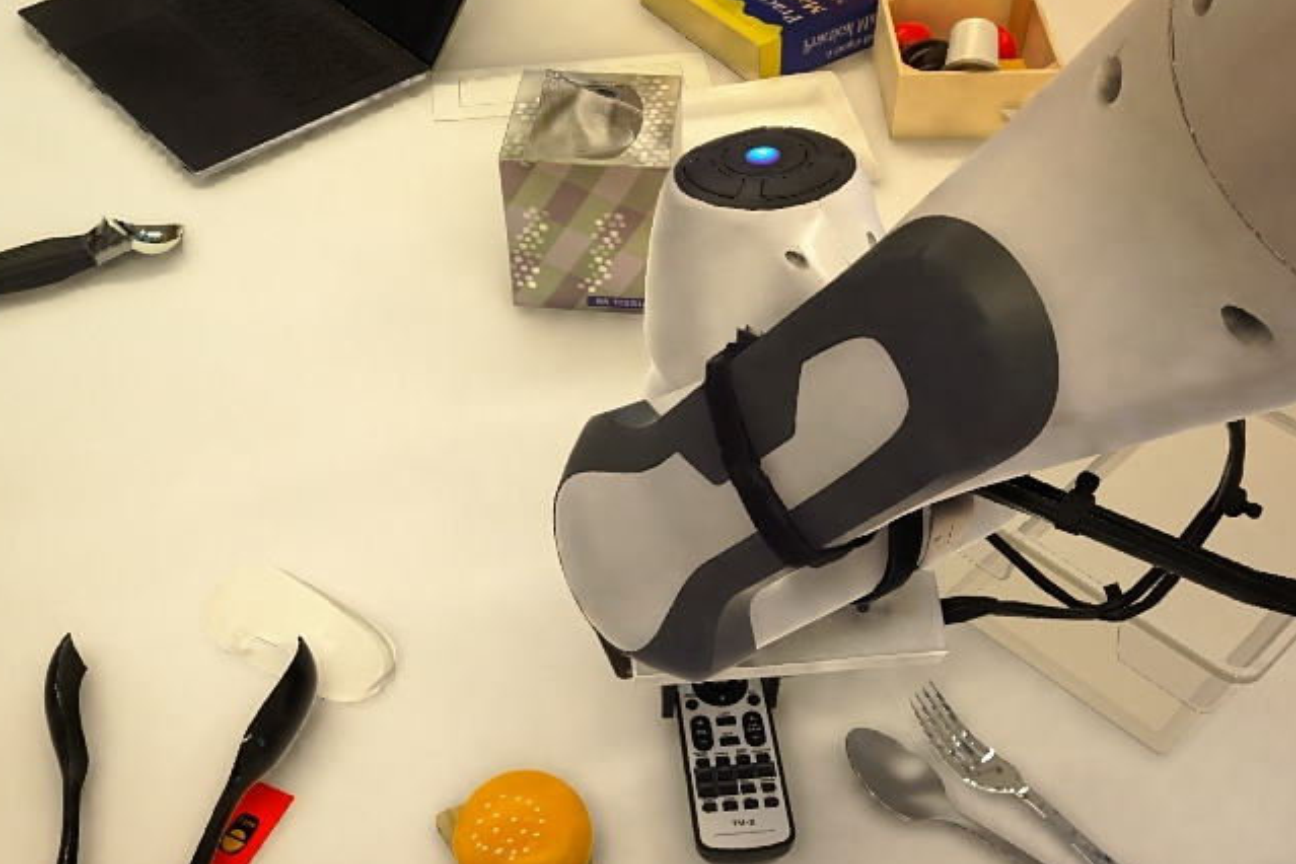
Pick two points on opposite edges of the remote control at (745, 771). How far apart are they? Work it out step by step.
True size ≈ 5.0 cm
Opposite edges: (685, 780), (782, 766)
Size in the image = √((782 - 685)² + (780 - 766)²) = 98 px
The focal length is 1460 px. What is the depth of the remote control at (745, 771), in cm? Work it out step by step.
Depth = focal length · true size / size in the image = 1460 · 5.0 / 98 = 74.5 cm
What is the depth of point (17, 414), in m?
1.001
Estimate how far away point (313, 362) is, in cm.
102.9
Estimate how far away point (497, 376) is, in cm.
101.3
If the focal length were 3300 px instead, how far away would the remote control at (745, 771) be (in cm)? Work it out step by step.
Depth = focal length · true size / size in the image = 3300 · 5.0 / 98 = 168.4 cm
